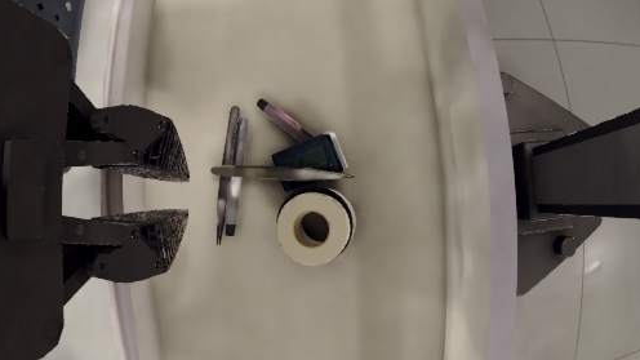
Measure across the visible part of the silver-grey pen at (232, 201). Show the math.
True size ~ 3.9 cm
Edge pixels: (230, 224), (235, 177)
Apparent size = sqrt((235 - 230)**2 + (224 - 177)**2) = 47 px
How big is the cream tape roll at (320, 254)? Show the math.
True size ~ 4.8 cm
Edge pixels: (287, 254), (338, 202)
Apparent size = sqrt((338 - 287)**2 + (254 - 202)**2) = 73 px
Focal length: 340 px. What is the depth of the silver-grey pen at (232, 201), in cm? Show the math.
Depth = focal length * true size / apparent size = 340 * 3.9 / 47 = 28.2 cm
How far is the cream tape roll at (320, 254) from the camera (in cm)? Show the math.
Depth = focal length * true size / apparent size = 340 * 4.8 / 73 = 22.4 cm
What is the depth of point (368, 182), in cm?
26.5
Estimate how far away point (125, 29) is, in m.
0.179
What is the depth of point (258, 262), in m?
0.280
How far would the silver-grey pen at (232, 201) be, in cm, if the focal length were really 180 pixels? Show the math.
Depth = focal length * true size / apparent size = 180 * 3.9 / 47 = 14.9 cm
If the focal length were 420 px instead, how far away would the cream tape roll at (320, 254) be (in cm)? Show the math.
Depth = focal length * true size / apparent size = 420 * 4.8 / 73 = 27.6 cm
